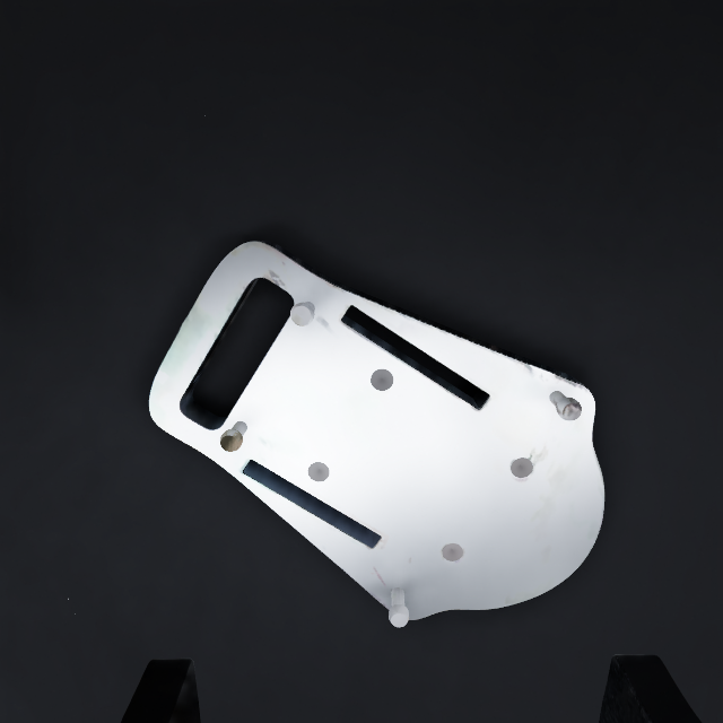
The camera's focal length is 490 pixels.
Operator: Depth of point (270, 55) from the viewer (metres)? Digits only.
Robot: 0.259
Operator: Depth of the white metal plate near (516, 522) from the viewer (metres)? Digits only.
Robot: 0.300
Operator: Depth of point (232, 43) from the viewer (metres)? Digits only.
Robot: 0.258
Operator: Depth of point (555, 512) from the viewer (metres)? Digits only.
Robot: 0.298
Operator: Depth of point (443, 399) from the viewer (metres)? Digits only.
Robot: 0.282
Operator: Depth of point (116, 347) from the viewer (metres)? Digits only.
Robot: 0.302
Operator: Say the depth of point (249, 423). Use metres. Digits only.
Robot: 0.289
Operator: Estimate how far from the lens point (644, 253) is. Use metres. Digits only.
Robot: 0.278
